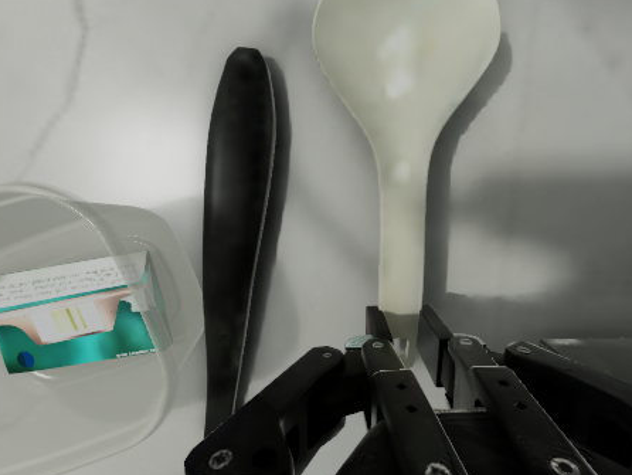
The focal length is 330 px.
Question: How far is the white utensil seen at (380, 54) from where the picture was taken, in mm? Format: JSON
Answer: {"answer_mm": 151}

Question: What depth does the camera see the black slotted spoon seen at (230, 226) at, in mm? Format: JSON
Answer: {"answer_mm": 174}

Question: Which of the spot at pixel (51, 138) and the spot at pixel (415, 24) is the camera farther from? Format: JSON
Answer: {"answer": "spot at pixel (51, 138)"}

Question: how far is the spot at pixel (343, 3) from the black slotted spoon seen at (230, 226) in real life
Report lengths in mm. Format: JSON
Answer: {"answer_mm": 113}

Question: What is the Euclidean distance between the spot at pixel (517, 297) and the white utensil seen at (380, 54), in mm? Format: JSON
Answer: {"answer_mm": 154}

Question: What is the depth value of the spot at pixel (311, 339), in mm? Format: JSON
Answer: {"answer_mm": 200}

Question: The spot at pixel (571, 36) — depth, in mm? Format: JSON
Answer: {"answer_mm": 164}

